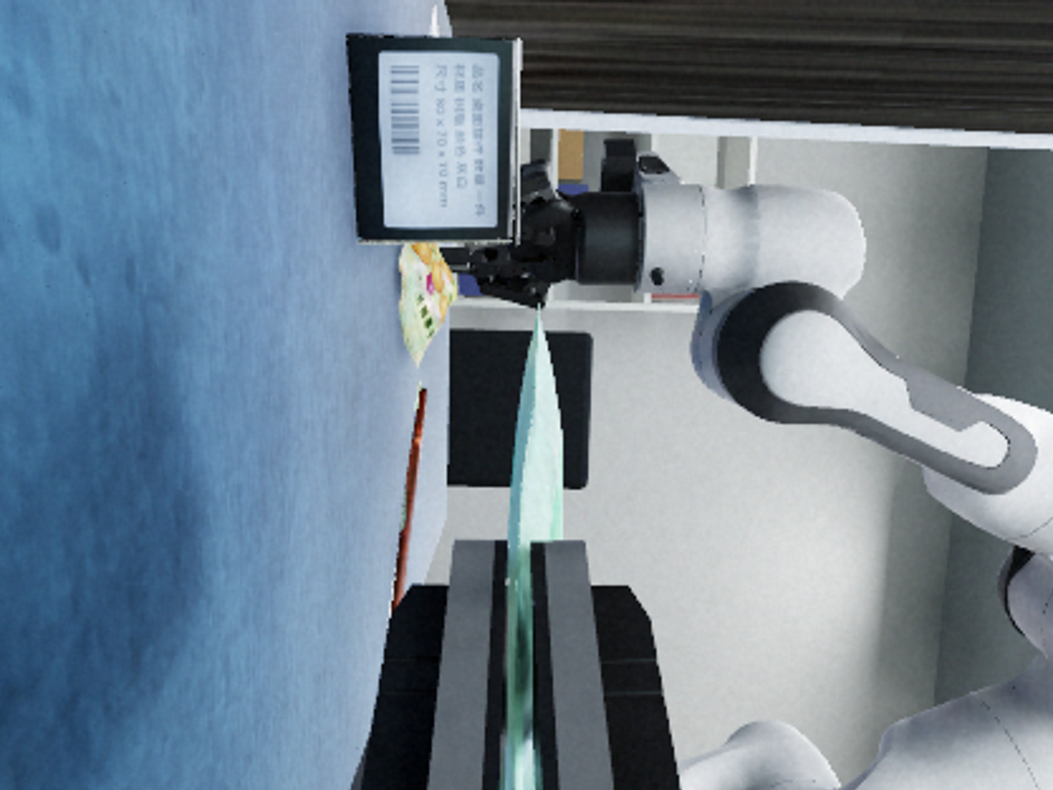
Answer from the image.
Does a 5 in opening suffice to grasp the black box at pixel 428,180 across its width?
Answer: Yep.
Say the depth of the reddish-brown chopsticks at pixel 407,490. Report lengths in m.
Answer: Roughly 0.656 m.
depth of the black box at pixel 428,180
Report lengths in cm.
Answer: Roughly 42.6 cm.
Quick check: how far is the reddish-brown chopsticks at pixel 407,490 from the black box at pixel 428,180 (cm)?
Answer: Roughly 29.6 cm.
